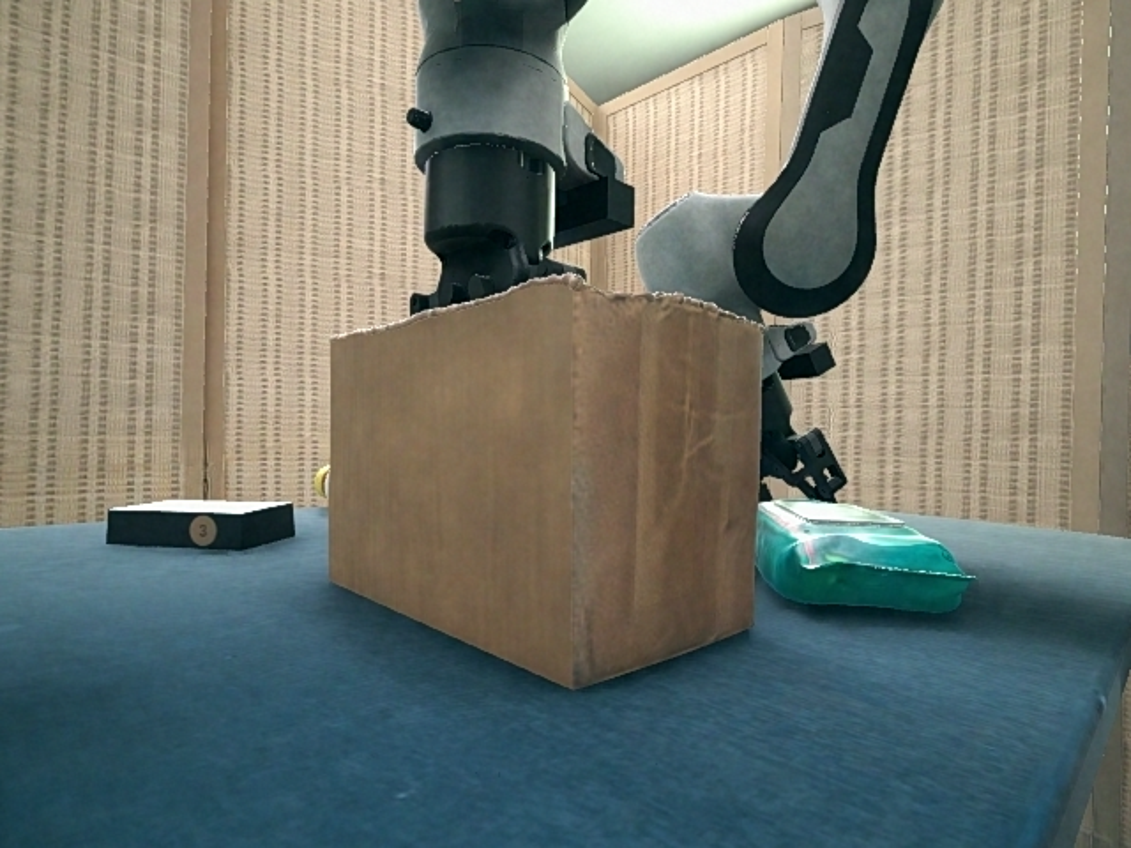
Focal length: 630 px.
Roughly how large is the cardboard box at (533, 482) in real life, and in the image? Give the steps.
True span ≈ 24.8 cm
Opposite edges: (328, 482), (759, 482)
Span in pixels = 759 - 328 = 431 px
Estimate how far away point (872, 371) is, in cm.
123.3
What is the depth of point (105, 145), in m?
1.013
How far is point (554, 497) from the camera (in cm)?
24.4
